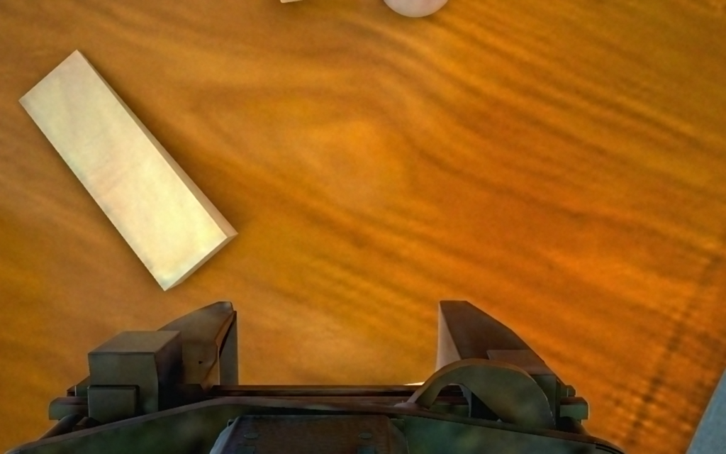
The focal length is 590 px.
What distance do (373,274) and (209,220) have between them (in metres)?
0.065

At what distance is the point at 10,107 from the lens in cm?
22.1

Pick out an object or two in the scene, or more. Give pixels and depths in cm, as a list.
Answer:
- long wooden wedge block (105,154): 21.3 cm

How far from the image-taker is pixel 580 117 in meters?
0.224

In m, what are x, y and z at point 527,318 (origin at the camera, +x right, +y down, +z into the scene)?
(0.064, 0.036, 0.228)

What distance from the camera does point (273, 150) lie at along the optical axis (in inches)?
8.78

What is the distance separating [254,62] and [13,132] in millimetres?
95

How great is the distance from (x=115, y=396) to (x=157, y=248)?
110 mm

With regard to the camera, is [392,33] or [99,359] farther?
[392,33]

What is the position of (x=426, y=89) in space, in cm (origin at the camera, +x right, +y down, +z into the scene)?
(2.4, -5.2, 22.3)

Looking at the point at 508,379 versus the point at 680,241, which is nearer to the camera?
the point at 508,379

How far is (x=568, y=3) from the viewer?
0.222m

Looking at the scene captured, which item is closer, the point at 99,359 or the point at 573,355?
the point at 99,359

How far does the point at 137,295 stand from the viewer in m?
0.225

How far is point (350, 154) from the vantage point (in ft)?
0.733

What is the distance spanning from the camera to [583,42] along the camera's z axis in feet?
0.730

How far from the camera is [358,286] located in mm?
226
